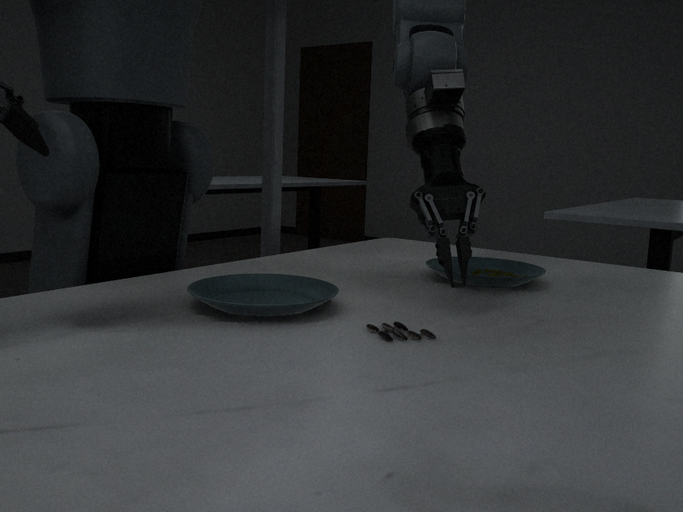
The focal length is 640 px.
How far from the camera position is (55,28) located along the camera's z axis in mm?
897

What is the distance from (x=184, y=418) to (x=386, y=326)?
294 mm

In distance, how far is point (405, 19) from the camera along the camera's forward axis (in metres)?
0.87

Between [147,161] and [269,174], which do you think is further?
[269,174]

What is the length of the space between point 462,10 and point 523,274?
0.42 m

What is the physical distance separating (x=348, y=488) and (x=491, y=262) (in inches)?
30.26

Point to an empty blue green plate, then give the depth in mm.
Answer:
(232,295), 820 mm

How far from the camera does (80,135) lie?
86.2 centimetres

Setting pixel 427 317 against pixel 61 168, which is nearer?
pixel 427 317

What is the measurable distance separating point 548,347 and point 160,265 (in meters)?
0.62

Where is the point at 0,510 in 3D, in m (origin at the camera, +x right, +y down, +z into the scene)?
(-0.175, 0.131, 0.333)

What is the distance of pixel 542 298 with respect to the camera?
89.6 centimetres

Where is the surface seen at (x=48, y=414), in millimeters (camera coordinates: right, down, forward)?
(-205, 111, 452)

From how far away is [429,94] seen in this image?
0.78m

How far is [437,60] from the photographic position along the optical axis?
813 millimetres

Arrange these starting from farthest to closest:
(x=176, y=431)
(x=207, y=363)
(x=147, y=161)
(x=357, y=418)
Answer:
(x=147, y=161) → (x=207, y=363) → (x=357, y=418) → (x=176, y=431)

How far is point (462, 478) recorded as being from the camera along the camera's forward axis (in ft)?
1.26

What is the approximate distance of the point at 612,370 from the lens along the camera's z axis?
0.59m
